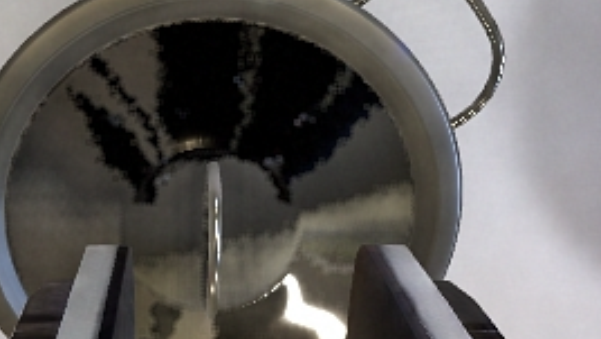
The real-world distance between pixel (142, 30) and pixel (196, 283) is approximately 5 centimeters.
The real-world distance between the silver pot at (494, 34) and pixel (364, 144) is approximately 3 centimeters.
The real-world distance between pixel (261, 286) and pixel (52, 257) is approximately 4 centimeters.
